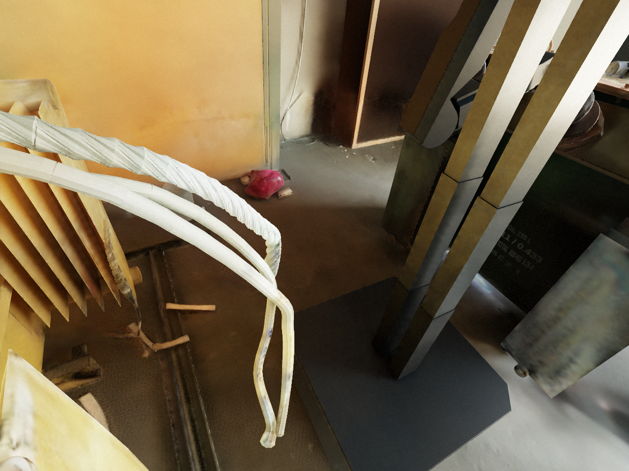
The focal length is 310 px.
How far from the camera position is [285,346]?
35.5cm

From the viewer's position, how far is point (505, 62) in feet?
1.586

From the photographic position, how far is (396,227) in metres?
1.657

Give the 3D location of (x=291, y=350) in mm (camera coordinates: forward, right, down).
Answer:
(357, -27, 134)

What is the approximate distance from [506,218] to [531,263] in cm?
95.1

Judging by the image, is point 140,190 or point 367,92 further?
point 367,92

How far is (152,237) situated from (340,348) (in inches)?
48.33

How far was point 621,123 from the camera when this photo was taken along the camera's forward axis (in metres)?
0.961

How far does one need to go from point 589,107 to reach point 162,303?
1733 mm

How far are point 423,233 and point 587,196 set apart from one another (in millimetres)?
819

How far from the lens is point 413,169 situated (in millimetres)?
1438

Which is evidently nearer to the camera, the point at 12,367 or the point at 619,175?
the point at 12,367

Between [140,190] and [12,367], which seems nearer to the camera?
[140,190]

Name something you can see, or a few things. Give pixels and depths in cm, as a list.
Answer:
- pink rag [259,185]: 215.3 cm

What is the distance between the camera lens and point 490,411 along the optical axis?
95.5 centimetres

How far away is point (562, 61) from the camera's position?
0.419 m

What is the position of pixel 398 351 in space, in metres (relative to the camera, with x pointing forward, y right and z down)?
(0.951, 0.262, 0.361)

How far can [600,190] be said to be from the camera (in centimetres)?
106.3
